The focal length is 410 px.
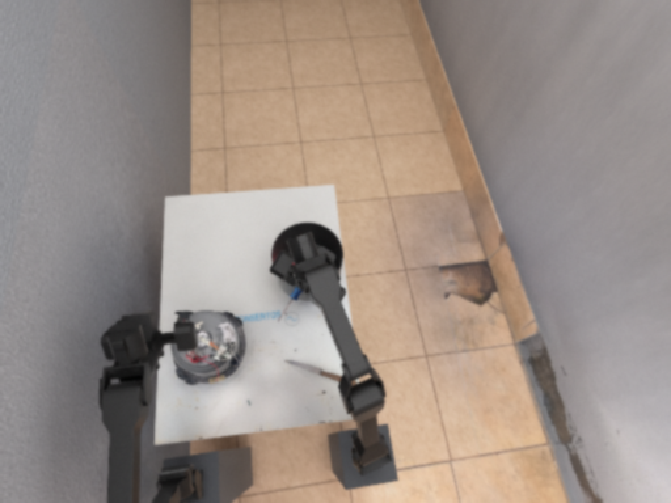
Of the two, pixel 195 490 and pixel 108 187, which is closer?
pixel 195 490

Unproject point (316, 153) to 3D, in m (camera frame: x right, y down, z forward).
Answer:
(-0.110, -0.565, 2.396)

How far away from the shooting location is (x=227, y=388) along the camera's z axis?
3.792ft

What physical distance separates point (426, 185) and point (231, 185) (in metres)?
1.088

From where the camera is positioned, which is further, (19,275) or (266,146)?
(266,146)

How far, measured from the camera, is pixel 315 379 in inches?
46.45

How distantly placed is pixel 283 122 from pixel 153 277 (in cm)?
136.6

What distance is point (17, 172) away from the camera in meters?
0.777

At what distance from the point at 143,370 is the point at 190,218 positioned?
2.336 ft

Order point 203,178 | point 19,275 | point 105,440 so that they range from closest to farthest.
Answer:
1. point 19,275
2. point 105,440
3. point 203,178

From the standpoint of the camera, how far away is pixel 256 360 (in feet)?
3.908

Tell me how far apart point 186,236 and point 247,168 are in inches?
42.12

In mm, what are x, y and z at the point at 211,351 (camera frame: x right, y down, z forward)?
(-309, 250, 1033)

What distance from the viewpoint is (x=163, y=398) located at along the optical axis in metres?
1.135

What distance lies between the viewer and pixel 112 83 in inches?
50.77

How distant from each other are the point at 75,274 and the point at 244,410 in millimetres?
549

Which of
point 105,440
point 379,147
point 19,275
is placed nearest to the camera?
point 19,275

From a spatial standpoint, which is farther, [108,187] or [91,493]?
[108,187]

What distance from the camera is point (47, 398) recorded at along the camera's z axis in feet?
2.603

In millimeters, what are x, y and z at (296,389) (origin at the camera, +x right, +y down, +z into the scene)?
(-109, 389, 1165)

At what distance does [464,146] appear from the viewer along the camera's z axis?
226.9 centimetres

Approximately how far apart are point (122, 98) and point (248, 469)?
4.589 feet

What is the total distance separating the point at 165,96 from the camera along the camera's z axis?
1.928 metres
